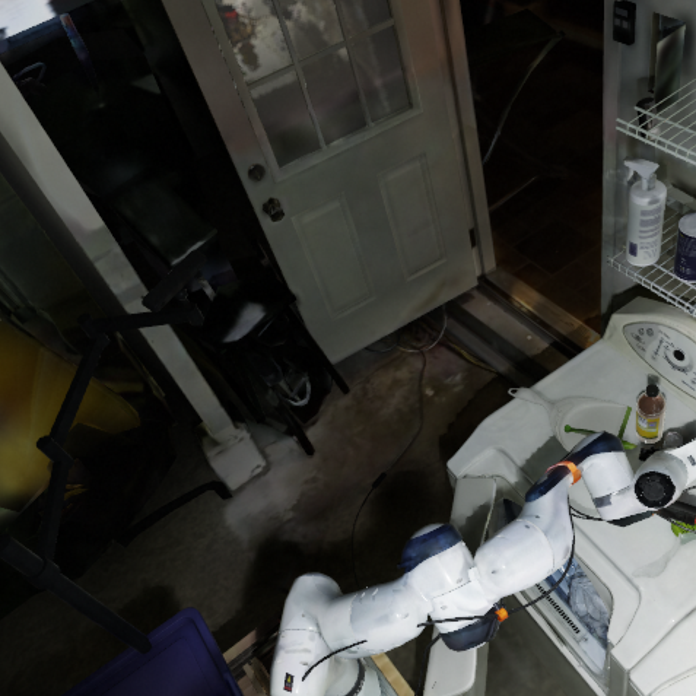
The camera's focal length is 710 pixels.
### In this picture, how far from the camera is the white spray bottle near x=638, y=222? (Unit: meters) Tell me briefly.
Estimated at 1.57 metres.

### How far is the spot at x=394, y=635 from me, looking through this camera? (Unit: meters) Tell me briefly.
Looks like 1.14 metres.

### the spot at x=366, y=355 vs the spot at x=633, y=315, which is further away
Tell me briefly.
Farther: the spot at x=366, y=355

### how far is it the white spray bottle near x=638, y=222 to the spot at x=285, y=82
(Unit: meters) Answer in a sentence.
I'd say 1.27 metres.

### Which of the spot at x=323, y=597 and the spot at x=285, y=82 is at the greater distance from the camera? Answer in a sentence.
That would be the spot at x=285, y=82.

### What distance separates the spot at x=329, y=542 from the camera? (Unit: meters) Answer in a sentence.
I'd say 2.78 metres.

